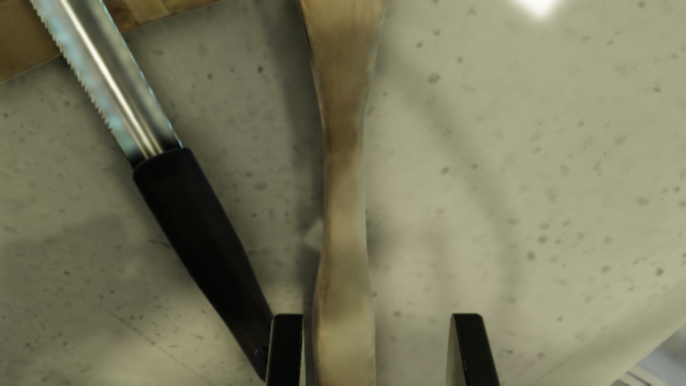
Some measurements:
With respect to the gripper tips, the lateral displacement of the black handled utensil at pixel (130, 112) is 8 cm left.
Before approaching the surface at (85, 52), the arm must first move 9 cm left and 4 cm up.
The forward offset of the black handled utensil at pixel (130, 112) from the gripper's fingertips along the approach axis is 8 cm.
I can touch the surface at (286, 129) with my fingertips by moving 3 cm left, 1 cm up and 10 cm forward.
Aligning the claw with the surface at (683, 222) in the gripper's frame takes 12 cm right and 3 cm down.
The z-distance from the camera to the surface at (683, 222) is 25 cm.
